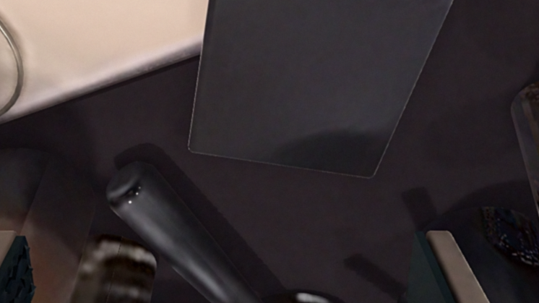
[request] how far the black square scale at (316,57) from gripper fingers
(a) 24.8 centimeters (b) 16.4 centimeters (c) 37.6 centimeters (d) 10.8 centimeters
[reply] (d) 10.8 centimeters
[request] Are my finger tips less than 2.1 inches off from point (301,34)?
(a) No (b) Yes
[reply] (a) No
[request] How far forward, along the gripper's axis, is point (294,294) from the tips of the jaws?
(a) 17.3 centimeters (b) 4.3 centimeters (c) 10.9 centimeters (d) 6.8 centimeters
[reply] (a) 17.3 centimeters
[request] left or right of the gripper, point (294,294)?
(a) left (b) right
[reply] (b) right
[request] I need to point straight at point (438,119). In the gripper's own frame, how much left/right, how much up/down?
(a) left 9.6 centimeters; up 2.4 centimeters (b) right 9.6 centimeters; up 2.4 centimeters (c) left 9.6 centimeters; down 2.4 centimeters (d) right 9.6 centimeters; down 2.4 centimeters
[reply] (d) right 9.6 centimeters; down 2.4 centimeters
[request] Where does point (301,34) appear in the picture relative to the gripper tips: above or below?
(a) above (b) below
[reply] (a) above
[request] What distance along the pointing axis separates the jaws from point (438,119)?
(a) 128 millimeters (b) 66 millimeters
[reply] (a) 128 millimeters
